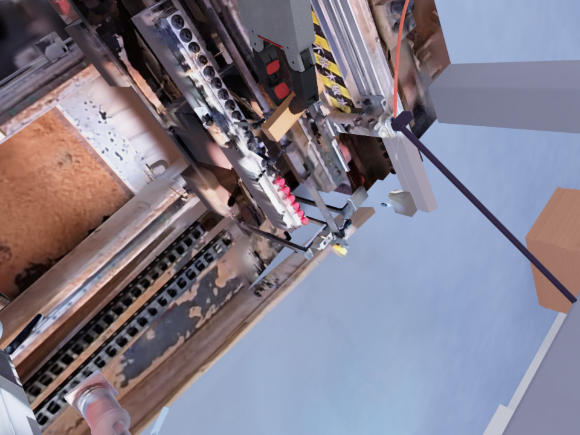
The red-orange hose seen at x=399, y=42 — depth (m)? 0.914 m
Determine the distance from pixel x=295, y=103 to the light wooden plank seen at x=275, y=127. Report lengths in m. 0.071 m
How far is the light wooden plank seen at x=275, y=127 from where the picture was taken (m)? 1.019 m
Assess if pixel x=319, y=57 is at a larger distance from the camera than pixel x=400, y=28. Yes or no? Yes
